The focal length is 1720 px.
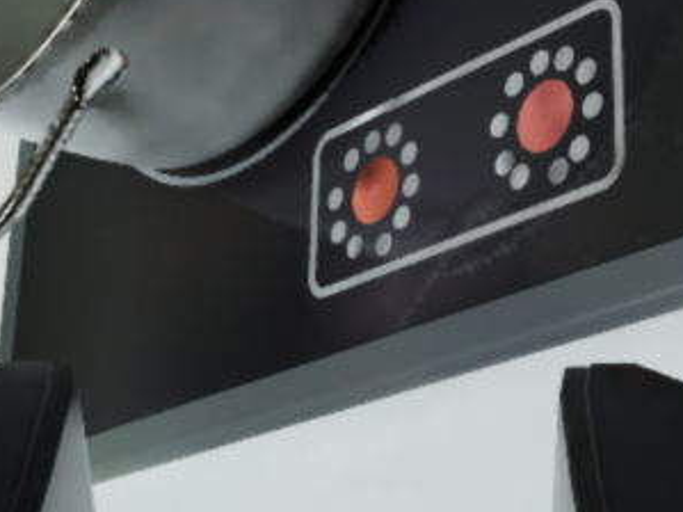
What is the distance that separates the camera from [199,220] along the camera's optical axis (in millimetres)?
308

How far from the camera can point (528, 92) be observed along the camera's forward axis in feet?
0.812

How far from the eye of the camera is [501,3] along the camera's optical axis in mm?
257

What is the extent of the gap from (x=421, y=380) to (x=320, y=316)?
2.6 centimetres

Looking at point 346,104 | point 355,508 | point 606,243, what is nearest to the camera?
point 606,243

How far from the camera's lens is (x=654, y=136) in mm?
226

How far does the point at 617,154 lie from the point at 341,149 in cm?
6.2

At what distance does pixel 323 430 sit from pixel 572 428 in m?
0.133

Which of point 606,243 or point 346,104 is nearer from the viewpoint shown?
point 606,243

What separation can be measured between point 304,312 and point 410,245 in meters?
0.026

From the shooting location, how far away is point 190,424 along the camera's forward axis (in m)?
0.294

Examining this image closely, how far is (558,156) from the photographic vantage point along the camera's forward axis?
0.239 m

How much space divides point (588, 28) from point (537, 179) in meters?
0.022

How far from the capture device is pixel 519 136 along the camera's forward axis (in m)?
0.246

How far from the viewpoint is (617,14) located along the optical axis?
237 millimetres

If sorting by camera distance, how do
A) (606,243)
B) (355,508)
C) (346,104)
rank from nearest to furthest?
(606,243) → (355,508) → (346,104)

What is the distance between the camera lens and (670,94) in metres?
0.225

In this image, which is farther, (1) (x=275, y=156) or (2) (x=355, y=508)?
(1) (x=275, y=156)

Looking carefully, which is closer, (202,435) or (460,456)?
(460,456)

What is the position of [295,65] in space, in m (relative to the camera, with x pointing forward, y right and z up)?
(0.274, -0.007, 0.030)

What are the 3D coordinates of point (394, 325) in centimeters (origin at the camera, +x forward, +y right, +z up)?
(25.8, 0.8, -1.0)

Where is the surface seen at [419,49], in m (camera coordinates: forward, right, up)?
(0.271, 0.012, 0.032)

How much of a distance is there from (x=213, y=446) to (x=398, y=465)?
48 mm
